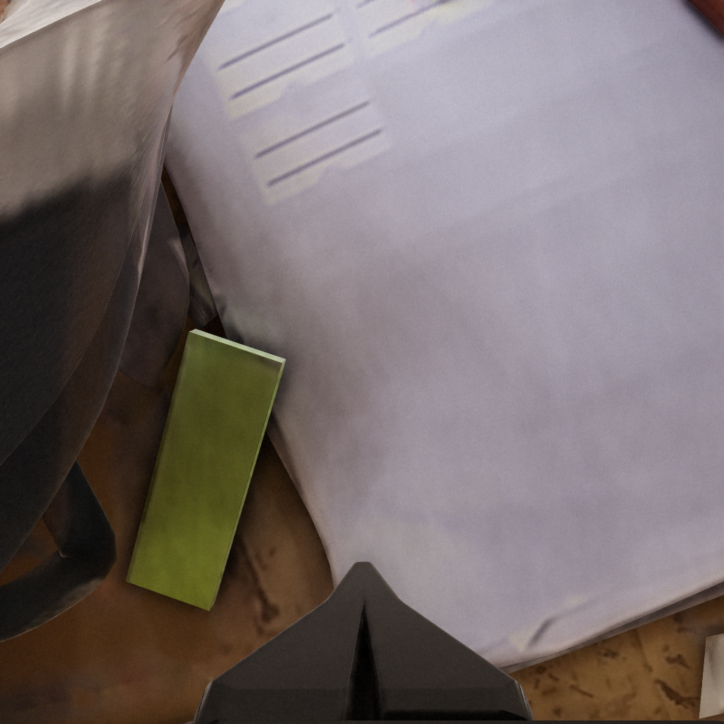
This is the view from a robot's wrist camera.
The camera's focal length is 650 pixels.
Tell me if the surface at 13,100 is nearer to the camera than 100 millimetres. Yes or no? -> Yes.
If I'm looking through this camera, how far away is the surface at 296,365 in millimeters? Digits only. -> 173
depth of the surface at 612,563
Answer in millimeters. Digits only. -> 177
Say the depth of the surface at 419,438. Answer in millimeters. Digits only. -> 175
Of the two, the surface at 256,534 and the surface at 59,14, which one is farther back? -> surface at 256,534
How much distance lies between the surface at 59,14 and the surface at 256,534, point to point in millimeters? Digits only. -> 145
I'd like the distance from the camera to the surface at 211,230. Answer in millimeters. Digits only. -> 168
